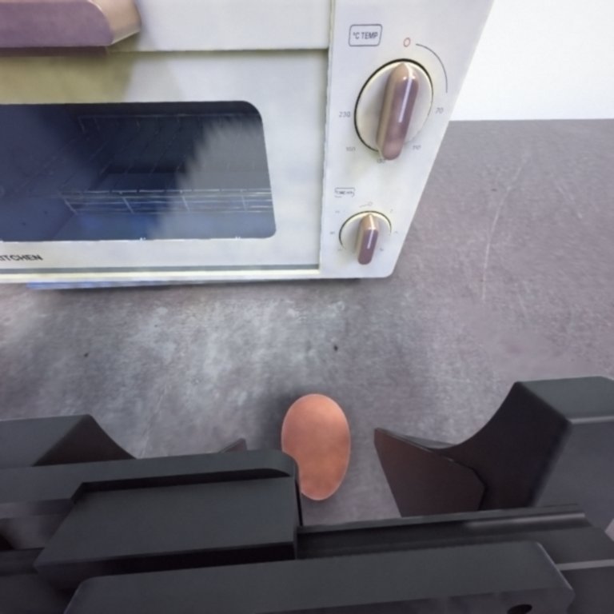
left/right + up/down from the tool axis to the spot at (395,203) Needs 6.0 centimeters to the right and 12.6 centimeters up to point at the spot at (395,203).
Work out how the tool tip must move in its own frame to touch the spot at (269,66). I'd say 1.7 centimeters to the left, 18.6 centimeters up and 4.7 centimeters forward.
Tell me whether the spot at (281,371) sits left of the fingers. Yes or no? Yes.
